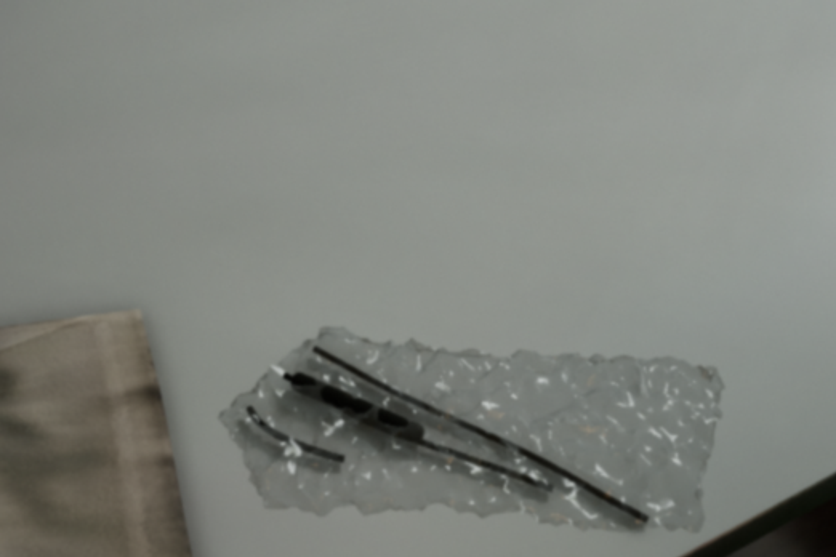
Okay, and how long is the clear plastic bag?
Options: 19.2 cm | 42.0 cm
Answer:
19.2 cm
